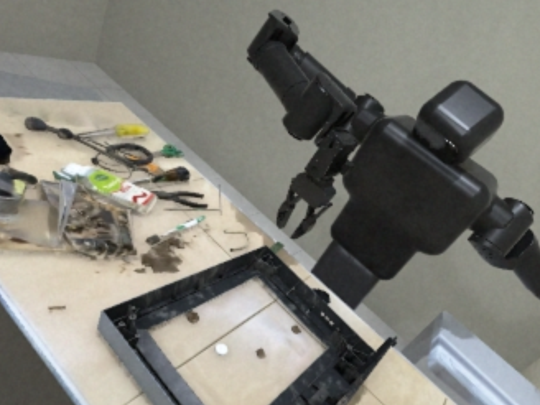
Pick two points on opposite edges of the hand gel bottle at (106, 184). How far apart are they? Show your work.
Real size ≈ 16.0 cm
Edges: (77, 171), (152, 205)
Size in the image = √((152 − 77)² + (205 − 171)²) = 82 px
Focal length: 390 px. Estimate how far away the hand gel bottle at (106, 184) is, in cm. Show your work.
Depth = focal length × real size ÷ size in the image = 390 × 16.0 ÷ 82 = 76.1 cm
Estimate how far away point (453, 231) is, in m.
0.917
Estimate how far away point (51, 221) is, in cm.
69.2
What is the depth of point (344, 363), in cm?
73.2
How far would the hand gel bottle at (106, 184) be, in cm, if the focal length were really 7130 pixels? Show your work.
Depth = focal length × real size ÷ size in the image = 7130 × 16.0 ÷ 82 = 1391.2 cm
